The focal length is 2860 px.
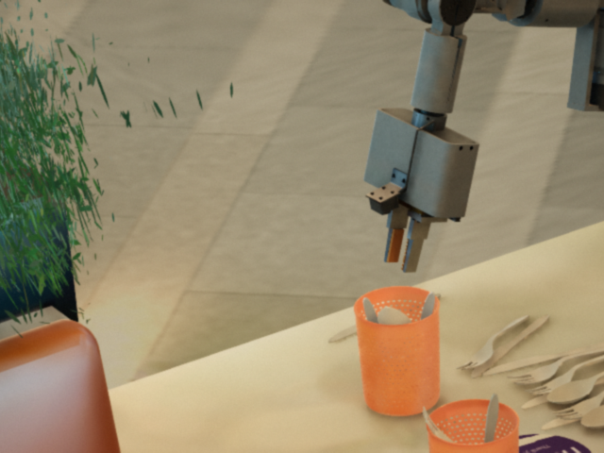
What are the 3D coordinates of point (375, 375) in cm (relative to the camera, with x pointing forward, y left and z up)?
(295.4, -7.5, -15.3)

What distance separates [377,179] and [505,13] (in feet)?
0.77

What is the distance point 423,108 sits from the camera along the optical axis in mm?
3083

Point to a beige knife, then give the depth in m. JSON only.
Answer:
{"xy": [526, 332], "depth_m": 3.111}

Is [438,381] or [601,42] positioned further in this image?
[601,42]

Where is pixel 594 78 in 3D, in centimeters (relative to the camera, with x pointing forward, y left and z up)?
(328.6, -33.6, 17.0)

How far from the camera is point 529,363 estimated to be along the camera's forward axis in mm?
3049

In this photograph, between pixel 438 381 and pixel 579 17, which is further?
pixel 579 17

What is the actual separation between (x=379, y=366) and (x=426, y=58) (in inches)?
13.90

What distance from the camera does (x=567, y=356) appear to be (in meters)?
3.04

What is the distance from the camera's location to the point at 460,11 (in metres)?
3.07

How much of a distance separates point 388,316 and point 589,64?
0.51 metres

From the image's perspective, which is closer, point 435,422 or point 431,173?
point 435,422

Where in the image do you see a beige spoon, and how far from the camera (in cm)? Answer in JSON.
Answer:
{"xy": [577, 389], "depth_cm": 298.7}

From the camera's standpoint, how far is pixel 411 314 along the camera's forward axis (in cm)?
300.3

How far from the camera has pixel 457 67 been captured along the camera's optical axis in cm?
307.6

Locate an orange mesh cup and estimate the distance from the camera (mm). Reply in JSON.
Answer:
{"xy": [375, 395], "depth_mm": 2967}

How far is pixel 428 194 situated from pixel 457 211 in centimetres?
3.7

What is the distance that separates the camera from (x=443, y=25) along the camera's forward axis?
306.3 cm

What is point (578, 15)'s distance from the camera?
126.57 inches
